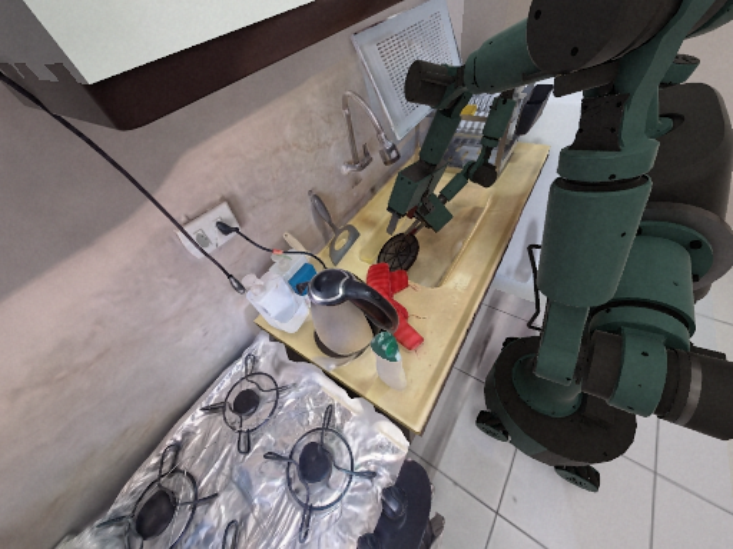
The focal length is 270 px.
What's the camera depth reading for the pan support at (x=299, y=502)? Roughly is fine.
0.53 m

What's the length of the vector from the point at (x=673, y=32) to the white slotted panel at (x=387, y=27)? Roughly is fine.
0.91 m

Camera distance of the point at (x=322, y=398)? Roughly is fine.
0.65 m

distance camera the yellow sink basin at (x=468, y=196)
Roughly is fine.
1.07 m

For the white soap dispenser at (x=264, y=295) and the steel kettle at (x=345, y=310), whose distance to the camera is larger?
the white soap dispenser

